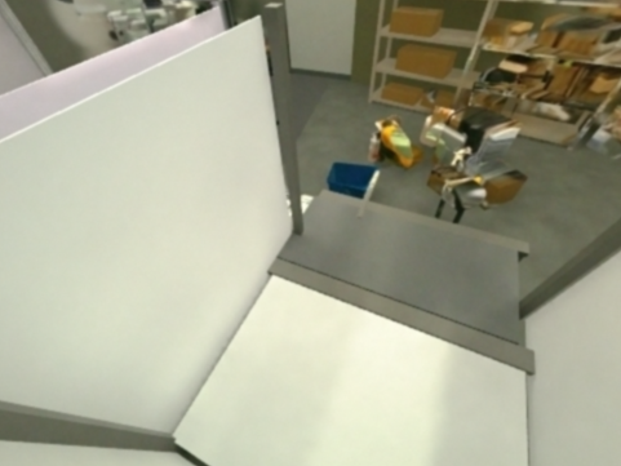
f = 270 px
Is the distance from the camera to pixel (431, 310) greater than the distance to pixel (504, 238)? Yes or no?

No.

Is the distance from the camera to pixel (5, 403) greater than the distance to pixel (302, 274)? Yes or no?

No.

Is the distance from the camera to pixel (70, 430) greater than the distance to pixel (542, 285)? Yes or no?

No.

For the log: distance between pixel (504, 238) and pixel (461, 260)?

Around 289 mm.

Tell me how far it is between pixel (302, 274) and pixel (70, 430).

Around 912 mm.

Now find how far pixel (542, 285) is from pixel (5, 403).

Around 1533 mm.

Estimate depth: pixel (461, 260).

Around 1312 mm.

